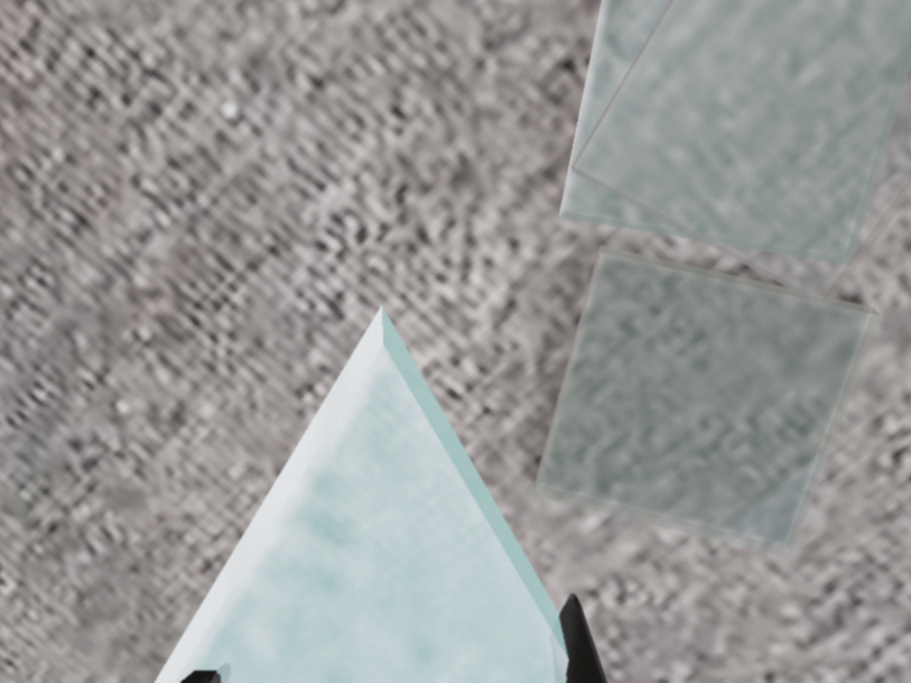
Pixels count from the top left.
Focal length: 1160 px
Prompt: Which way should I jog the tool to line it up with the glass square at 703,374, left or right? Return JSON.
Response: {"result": "right"}

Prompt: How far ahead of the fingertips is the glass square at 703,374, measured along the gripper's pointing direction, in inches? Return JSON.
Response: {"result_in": 3.8}

